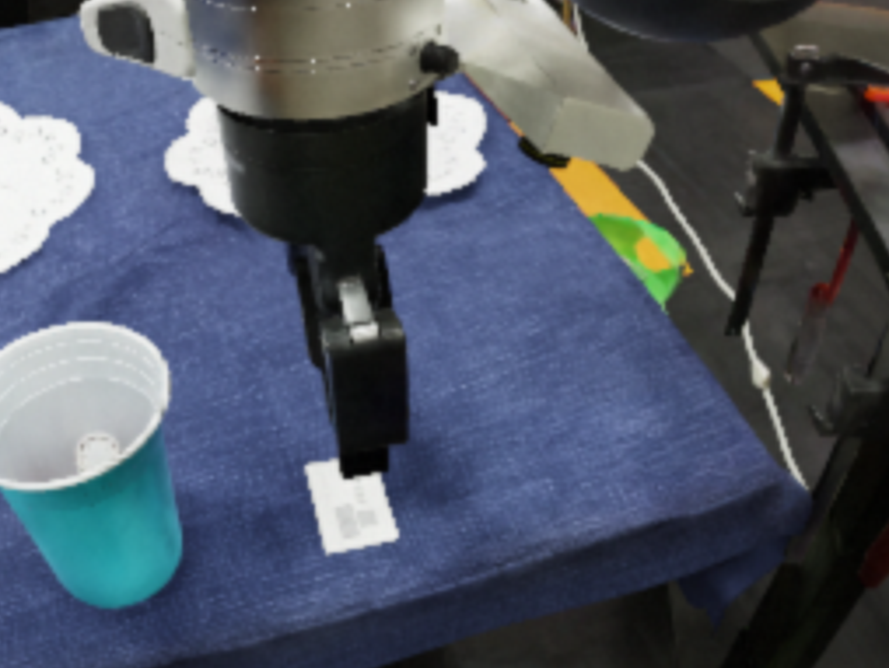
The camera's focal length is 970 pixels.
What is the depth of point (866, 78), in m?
0.546
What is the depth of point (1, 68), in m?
0.887
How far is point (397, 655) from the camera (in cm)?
49.8
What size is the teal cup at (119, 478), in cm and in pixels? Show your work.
True size ≈ 13.3 cm
Opposite edges: (10, 343), (181, 555)
Size in pixels = √((181 − 10)² + (555 − 343)²) = 272 px
